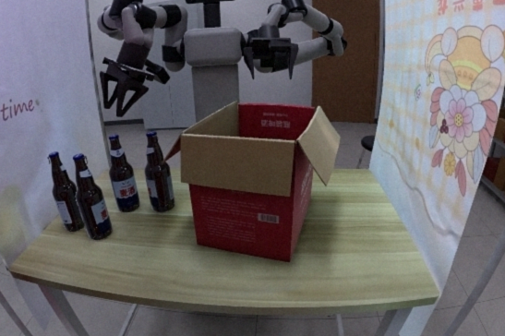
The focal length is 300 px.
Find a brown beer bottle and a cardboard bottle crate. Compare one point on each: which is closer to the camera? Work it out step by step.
Brown beer bottle: at (154, 169), depth ≈ 74.4 cm
Cardboard bottle crate: at (254, 220), depth ≈ 58.0 cm
Compare the depths: 58.0 < 74.4
Closer to the camera: cardboard bottle crate
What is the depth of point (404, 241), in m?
0.626
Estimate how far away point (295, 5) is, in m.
0.678
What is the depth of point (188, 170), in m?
0.548
